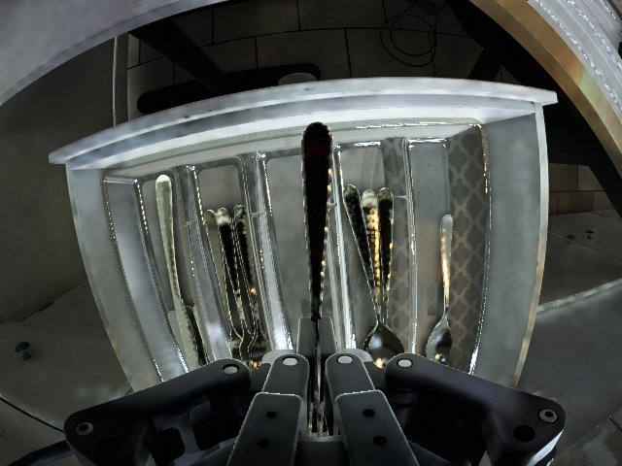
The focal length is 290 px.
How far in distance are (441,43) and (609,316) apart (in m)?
0.977

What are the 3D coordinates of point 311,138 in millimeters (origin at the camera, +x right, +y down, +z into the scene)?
(0, -38, 112)

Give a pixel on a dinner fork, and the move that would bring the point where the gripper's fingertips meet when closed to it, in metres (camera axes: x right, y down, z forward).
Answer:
(210, 230), offset (-0.094, -0.050, 0.124)

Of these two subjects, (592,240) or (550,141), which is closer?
(550,141)

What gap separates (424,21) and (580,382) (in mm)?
1108

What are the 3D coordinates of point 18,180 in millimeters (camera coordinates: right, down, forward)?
(-674, -122, 414)

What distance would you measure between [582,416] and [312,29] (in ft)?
3.647

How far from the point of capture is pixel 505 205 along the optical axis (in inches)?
8.90

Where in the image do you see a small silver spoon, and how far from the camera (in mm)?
(438,336), 280 mm

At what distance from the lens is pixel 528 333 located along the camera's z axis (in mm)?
201

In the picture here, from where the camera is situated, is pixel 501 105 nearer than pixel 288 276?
Yes

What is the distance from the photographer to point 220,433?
75 mm

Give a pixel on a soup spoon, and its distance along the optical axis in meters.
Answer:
(369, 196), 0.247 meters

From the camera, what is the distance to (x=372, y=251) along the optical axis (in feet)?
0.841

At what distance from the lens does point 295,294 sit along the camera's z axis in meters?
0.270

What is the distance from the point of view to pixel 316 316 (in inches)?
4.79

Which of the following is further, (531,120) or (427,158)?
(427,158)

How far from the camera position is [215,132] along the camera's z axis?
6.99 inches

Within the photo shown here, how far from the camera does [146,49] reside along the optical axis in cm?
80.5

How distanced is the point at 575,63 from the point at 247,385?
0.396 m
